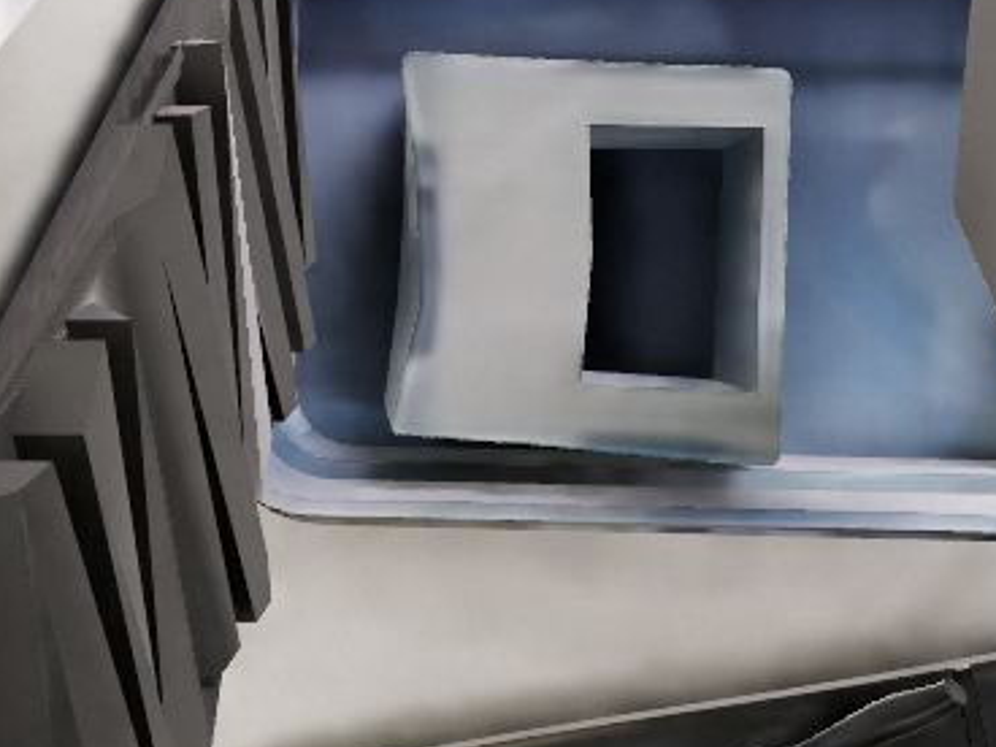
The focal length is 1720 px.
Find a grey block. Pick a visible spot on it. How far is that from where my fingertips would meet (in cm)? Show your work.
Where the fingertips would meet: at (629, 58), depth ≈ 8.5 cm
Grey block: at (499, 152), depth ≈ 10.4 cm
Ahead = object depth - fingertip depth = 10.4 - 8.5 = 1.9 cm
Right of the fingertips ≈ -0.7 cm
Down from the fingertips ≈ 0.3 cm
Distance = √(ahead² + right² + down²) = √(1.9² + (-0.7)² + 0.3²) = 2.0 cm
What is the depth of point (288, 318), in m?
0.08
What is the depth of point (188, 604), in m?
0.06
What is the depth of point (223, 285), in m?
0.07
